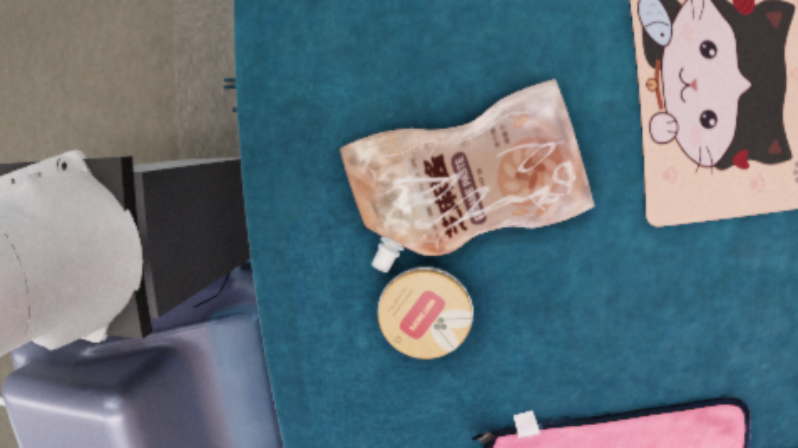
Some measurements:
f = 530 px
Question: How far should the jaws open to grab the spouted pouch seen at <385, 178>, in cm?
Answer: 8.6 cm

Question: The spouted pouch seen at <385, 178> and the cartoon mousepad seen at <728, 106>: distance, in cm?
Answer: 30.2 cm

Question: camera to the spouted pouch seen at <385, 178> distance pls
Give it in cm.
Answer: 40.5 cm

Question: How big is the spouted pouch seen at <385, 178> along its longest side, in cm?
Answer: 17.9 cm

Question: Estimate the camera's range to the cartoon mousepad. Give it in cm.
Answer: 42.2 cm

